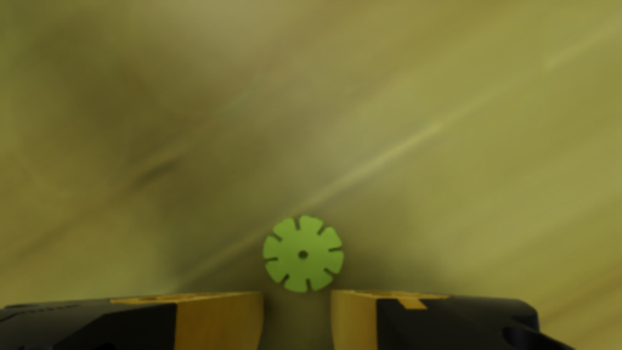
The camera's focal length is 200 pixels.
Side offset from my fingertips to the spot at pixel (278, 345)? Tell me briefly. Something like 0.9 cm to the left.
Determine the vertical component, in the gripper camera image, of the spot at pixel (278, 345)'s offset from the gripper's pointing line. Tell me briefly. Offset is 1.8 cm down.
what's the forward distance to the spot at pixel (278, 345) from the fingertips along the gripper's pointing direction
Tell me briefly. Close to 0.6 cm.
